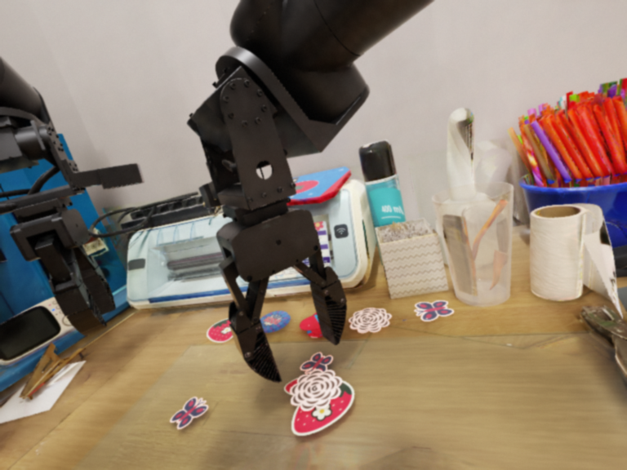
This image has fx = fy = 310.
How far is the tall clear cup near column 482, row 216 from me, looking through this camera (millimetres)?
Answer: 338 millimeters
what depth is the patterned white box near column 417, row 259 at
In millimetres, please.
Answer: 431 millimeters
Which has more distance from the camera: the point at column 205, row 328 or the white paper roll near column 560, row 246?
Answer: the point at column 205, row 328
Give me the depth of the point at column 324, row 326. In millimetres, please.
Answer: 344 millimeters
Tell me the distance from the camera to the point at column 341, row 244. In millimetres, please.
Answer: 490 millimeters
Order the point at column 272, row 301 and the point at column 428, row 241 by distance to the camera: which is closest?
Answer: the point at column 428, row 241
How much distance separates the camera from the point at column 303, row 75 (millimetres)?
Answer: 257 millimeters
